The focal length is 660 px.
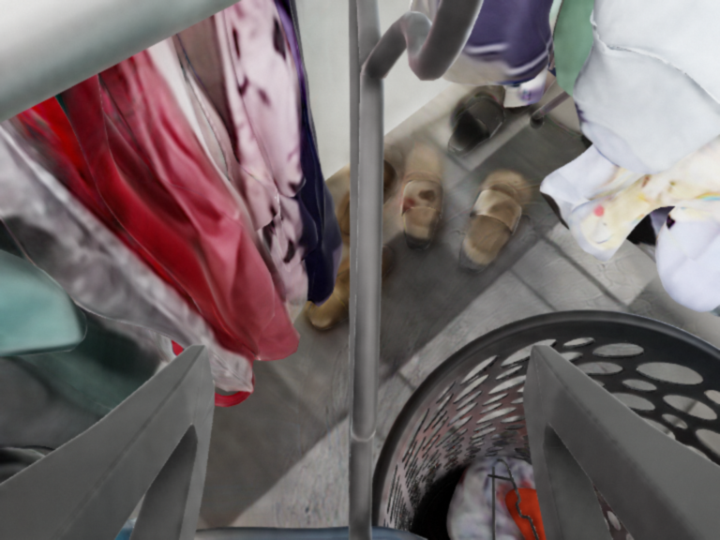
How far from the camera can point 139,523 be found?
0.351 feet

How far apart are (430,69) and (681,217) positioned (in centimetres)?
61.9

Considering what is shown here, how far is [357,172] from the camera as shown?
0.205 meters

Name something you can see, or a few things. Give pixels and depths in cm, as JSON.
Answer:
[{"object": "black laundry basket", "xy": [507, 343], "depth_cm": 65.0}, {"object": "red dress", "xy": [223, 297], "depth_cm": 58.7}, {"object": "pale pink garment", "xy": [223, 157], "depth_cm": 50.1}, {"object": "beige slipper", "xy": [481, 242], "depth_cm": 128.8}, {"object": "brown garment", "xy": [202, 58], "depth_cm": 43.2}]

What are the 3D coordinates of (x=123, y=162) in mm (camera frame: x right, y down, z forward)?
(-151, -68, 421)

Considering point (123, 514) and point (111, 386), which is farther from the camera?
point (111, 386)

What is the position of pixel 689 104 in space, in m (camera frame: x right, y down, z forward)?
(0.229, -0.115, 0.460)

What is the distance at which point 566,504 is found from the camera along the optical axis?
10.9cm

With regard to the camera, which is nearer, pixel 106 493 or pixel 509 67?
pixel 106 493

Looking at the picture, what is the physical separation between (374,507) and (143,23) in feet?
1.821

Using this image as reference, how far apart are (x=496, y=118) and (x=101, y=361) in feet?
3.454

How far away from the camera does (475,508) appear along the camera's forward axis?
1034mm

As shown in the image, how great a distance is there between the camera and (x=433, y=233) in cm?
130.2

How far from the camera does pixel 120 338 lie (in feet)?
1.829

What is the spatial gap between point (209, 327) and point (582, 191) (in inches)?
14.97

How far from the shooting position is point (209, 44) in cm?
42.3

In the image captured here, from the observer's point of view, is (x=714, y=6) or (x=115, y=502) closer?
(x=115, y=502)

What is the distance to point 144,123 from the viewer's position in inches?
16.54
